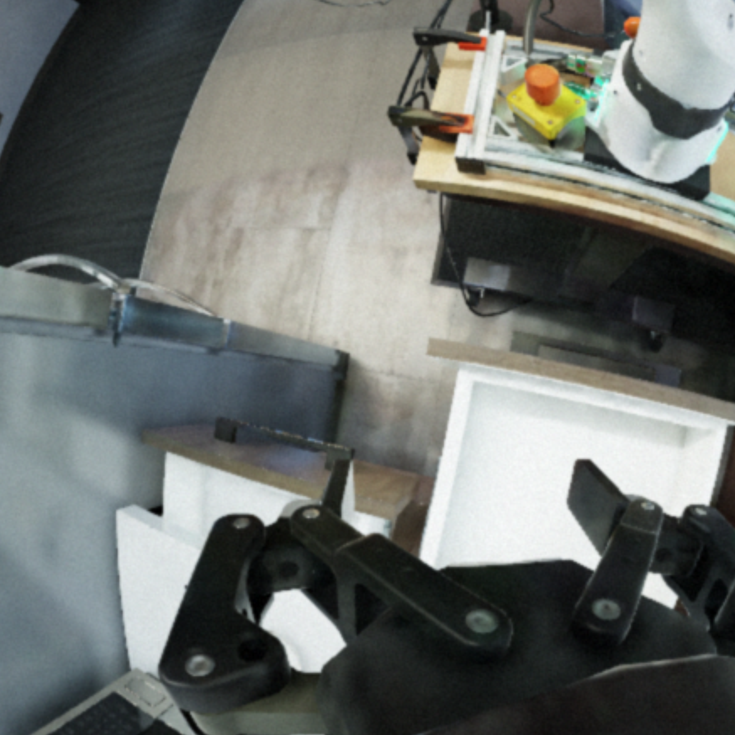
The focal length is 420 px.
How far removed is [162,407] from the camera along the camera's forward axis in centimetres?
60.8

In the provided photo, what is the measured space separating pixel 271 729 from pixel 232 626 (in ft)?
0.071

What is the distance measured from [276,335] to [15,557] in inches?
26.41

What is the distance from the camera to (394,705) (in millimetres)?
51

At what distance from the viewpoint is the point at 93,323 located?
463 millimetres

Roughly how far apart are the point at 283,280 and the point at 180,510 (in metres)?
0.997

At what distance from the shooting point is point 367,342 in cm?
132.2

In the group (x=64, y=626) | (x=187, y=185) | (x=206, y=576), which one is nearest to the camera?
(x=206, y=576)

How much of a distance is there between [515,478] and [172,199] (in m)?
1.814

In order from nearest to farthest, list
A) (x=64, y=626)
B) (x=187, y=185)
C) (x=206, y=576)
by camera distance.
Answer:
(x=206, y=576) < (x=64, y=626) < (x=187, y=185)

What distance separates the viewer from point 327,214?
139.9 cm

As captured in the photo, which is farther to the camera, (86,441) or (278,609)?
(86,441)

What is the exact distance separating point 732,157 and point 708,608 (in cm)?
66.3

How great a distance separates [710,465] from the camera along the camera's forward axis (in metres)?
0.346

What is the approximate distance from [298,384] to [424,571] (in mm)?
985

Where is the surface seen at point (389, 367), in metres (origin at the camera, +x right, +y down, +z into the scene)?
(0.067, 0.000, 1.294)

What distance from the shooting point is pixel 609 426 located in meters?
0.460

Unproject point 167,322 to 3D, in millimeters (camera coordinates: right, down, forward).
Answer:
(-306, -75, 594)

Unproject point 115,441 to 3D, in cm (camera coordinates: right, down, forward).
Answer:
(-36.2, 9.5, 52.0)

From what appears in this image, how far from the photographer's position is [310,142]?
1.448 metres

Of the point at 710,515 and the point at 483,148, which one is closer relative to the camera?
the point at 710,515

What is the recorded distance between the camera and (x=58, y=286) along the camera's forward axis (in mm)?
401

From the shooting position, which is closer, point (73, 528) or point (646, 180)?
point (646, 180)
